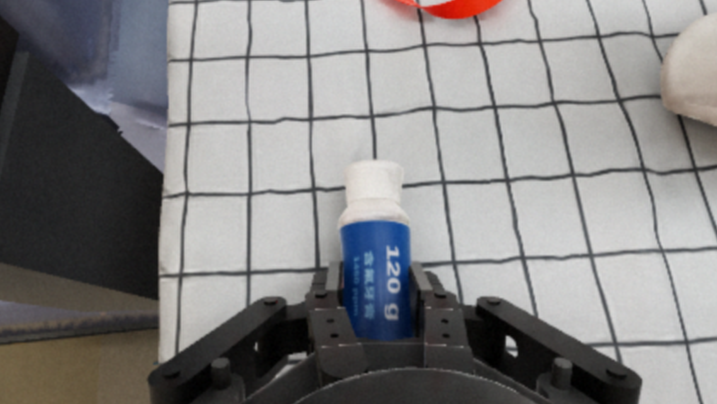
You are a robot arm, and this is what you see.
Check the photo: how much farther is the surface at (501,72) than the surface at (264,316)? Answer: About 13 centimetres
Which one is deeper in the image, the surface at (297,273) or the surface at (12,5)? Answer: The surface at (12,5)
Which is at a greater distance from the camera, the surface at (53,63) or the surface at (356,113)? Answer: The surface at (53,63)
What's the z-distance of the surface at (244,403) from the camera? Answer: About 10 centimetres
